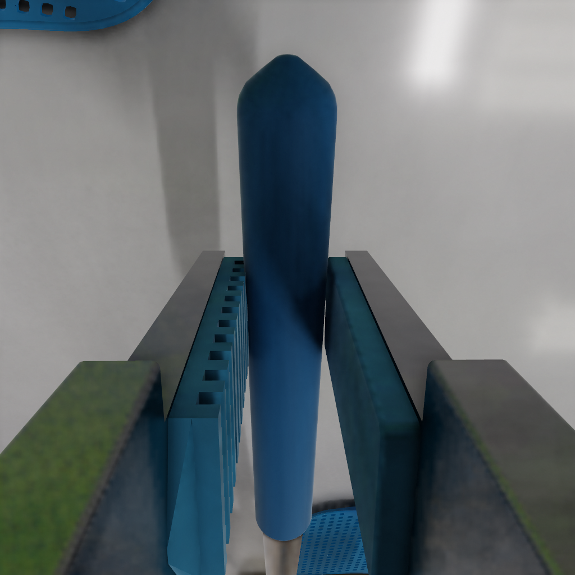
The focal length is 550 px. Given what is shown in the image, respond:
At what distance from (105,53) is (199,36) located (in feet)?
0.069

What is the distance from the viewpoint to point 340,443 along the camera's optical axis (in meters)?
0.232

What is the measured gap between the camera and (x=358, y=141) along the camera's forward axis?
0.134 meters

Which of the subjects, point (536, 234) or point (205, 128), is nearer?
point (205, 128)

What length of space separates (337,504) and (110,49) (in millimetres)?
231

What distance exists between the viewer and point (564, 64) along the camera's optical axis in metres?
0.122

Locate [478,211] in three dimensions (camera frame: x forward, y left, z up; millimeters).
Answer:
(149, -52, 21)

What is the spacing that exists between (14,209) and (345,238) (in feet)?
0.297

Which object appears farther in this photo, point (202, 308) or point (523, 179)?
point (523, 179)

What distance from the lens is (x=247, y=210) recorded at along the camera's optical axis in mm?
71

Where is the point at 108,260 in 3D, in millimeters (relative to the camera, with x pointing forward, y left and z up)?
(160, 53, 8)

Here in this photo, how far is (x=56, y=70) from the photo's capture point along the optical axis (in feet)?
0.398

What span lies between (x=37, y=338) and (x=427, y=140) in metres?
0.139

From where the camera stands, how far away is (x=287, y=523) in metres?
0.111

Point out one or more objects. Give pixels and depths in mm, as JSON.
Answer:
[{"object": "blue handle grip", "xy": [284, 302], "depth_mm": 77}]

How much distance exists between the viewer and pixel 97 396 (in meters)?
0.034

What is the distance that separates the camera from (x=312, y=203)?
69 mm

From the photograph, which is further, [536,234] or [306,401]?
[536,234]
